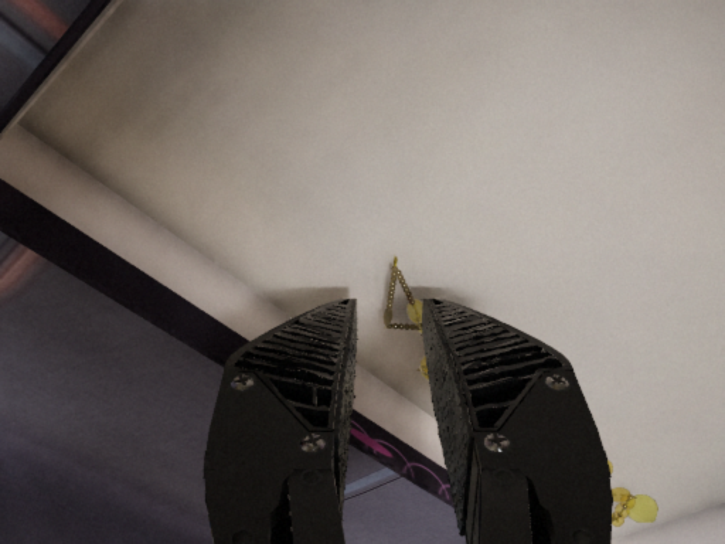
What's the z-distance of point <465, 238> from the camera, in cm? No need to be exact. 19 centimeters
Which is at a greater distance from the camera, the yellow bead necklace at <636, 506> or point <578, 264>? The yellow bead necklace at <636, 506>
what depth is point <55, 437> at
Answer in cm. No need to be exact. 27 centimeters
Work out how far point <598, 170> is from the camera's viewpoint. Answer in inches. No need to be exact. 7 inches
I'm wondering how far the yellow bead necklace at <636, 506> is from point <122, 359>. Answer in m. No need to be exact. 0.21 meters
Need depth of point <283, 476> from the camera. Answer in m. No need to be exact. 0.12 meters
